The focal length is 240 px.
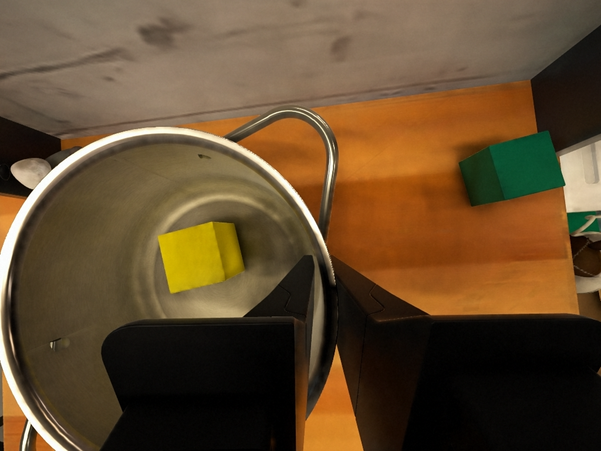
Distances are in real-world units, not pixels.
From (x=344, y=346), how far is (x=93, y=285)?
0.427 ft

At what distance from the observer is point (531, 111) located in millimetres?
149

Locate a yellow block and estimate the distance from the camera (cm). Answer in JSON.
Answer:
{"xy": [222, 256], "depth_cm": 11.5}

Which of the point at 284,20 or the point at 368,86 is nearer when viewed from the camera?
the point at 284,20

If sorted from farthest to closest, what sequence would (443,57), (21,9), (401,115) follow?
(401,115) → (443,57) → (21,9)

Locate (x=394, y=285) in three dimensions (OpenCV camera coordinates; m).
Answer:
(0.060, 0.038, 0.154)

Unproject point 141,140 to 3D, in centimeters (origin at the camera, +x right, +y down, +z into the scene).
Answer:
(-5.8, -3.1, 8.8)

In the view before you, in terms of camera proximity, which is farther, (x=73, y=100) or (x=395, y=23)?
(x=73, y=100)

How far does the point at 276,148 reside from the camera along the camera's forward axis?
165mm

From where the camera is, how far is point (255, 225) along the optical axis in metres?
0.144

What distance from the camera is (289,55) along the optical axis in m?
0.115

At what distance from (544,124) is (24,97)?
0.297 metres

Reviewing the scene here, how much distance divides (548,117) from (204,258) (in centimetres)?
20.9

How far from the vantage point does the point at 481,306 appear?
0.148 m

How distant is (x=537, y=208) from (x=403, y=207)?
0.079 m

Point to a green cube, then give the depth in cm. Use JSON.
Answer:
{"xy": [492, 169], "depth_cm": 12.5}

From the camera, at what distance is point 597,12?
4.12 inches

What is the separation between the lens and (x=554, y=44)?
0.122 m

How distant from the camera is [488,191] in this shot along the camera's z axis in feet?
0.432
